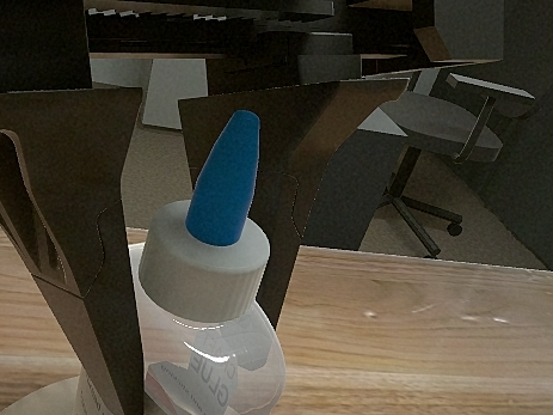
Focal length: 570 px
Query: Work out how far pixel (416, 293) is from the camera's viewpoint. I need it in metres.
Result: 0.374 metres
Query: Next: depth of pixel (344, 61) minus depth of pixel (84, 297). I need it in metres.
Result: 0.039 metres
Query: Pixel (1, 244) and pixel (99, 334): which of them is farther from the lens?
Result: pixel (1, 244)
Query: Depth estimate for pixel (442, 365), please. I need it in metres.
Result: 0.321 metres
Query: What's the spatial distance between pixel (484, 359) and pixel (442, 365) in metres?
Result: 0.031 metres
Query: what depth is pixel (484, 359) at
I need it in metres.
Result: 0.337 metres
